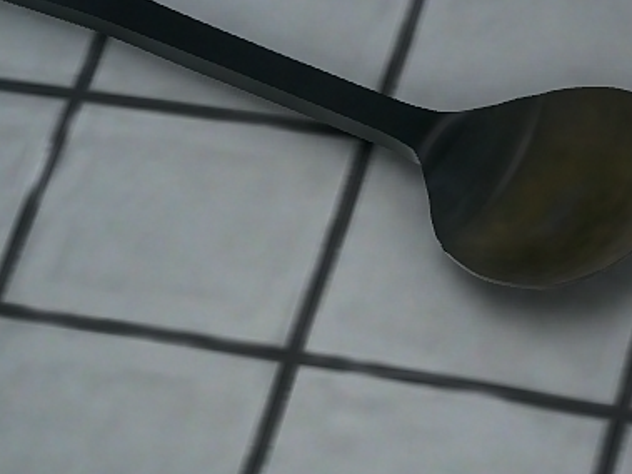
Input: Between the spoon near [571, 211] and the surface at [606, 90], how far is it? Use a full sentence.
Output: The direct distance between the surface at [606, 90] and the spoon near [571, 211] works out to 17 mm.
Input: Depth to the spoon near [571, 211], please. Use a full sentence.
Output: Seen from the camera, the spoon near [571, 211] lies at a depth of 394 mm.
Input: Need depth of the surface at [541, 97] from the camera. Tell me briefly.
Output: The surface at [541, 97] sits 401 mm from the camera.
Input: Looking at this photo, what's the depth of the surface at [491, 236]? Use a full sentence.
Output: The camera sees the surface at [491, 236] at a depth of 395 mm.
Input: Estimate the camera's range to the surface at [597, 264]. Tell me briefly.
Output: The surface at [597, 264] is at a depth of 378 mm.
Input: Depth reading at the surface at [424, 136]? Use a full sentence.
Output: From where the picture was taken, the surface at [424, 136] is about 399 mm away.
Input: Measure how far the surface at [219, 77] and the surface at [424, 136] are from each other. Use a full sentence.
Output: The surface at [424, 136] lies at a distance from the surface at [219, 77] of about 38 mm.
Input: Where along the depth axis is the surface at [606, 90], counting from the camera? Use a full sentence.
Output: Relative to the camera, the surface at [606, 90] sits at a depth of 395 mm.
